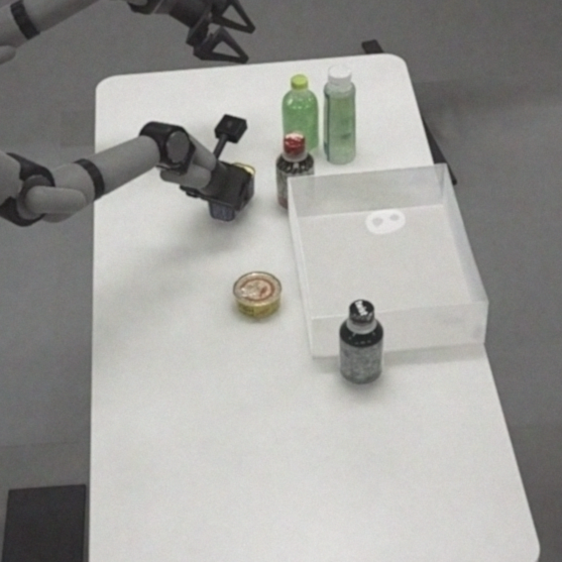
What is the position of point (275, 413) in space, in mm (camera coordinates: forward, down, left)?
(1965, 192, 9)

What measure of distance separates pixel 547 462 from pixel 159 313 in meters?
1.123

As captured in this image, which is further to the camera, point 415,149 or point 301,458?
point 415,149

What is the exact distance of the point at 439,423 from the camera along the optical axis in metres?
1.941

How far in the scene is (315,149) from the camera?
2390 mm

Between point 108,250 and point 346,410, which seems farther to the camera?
point 108,250

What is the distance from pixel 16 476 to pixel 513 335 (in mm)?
1202

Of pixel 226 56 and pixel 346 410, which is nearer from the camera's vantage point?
pixel 346 410

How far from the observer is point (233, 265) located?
2.200 meters

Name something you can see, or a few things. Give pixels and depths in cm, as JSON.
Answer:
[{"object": "white bin", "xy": [351, 248], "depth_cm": 221.6}, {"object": "green bottle", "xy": [334, 154], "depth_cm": 235.9}, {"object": "black bottle", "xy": [364, 341], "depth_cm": 193.5}]

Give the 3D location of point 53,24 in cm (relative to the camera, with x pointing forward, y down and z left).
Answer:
(219.5, -41.3, 36.7)

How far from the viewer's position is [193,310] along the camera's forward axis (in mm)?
2126

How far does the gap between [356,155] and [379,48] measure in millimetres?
1680

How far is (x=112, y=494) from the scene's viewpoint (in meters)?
1.867

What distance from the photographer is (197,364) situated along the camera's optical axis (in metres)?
2.041

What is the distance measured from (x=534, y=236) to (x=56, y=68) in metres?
1.525

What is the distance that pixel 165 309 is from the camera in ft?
6.986

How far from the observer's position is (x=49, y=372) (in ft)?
10.249
